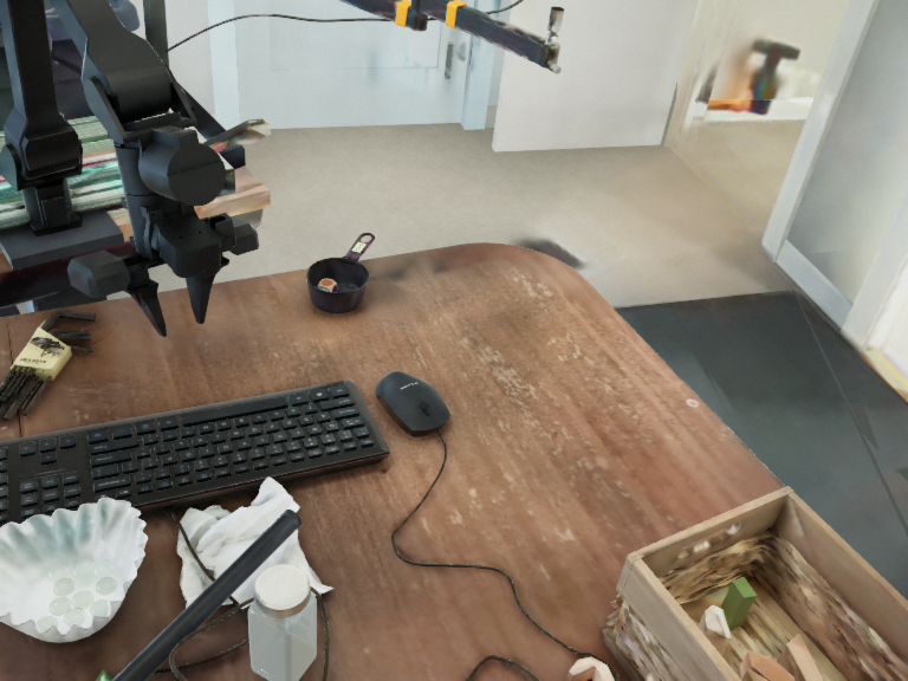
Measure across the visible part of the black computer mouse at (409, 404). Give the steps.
Actual size ≈ 6.2 cm
Opposite edges: (393, 420), (431, 385)
Size in the image = √((431 − 393)² + (420 − 385)²) = 52 px
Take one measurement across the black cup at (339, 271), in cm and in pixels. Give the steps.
Actual size ≈ 8.0 cm
Opposite edges: (308, 267), (368, 276)
Size in the image = √((368 − 308)² + (276 − 267)²) = 61 px
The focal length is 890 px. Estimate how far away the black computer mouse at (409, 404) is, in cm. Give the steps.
Distance = focal length × actual size ÷ size in the image = 890 × 6.2 ÷ 52 = 106.1 cm
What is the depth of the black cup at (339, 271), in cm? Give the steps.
Distance = focal length × actual size ÷ size in the image = 890 × 8.0 ÷ 61 = 116.7 cm
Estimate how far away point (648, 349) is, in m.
1.172
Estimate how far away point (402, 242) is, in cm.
272.1
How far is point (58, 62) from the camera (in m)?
1.307
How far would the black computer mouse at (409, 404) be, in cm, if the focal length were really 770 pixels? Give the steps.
Distance = focal length × actual size ÷ size in the image = 770 × 6.2 ÷ 52 = 91.8 cm
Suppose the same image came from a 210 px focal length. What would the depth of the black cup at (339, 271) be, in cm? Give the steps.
Distance = focal length × actual size ÷ size in the image = 210 × 8.0 ÷ 61 = 27.5 cm
